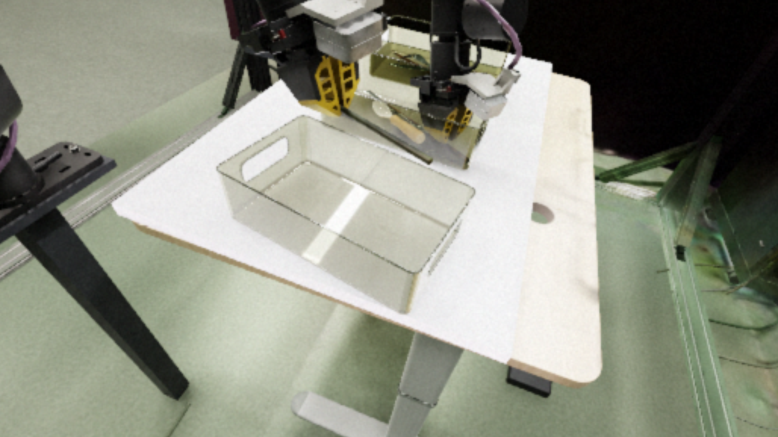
Operator: how long the smoky clear plastic bin at (395, 242) is in meters?
Robot: Around 0.274 metres, longest side.
Operator: ok so the black chopstick and the smoky clear plastic bin at (395, 242), which one is further away from the camera in this shot
Robot: The smoky clear plastic bin, it's more distant.
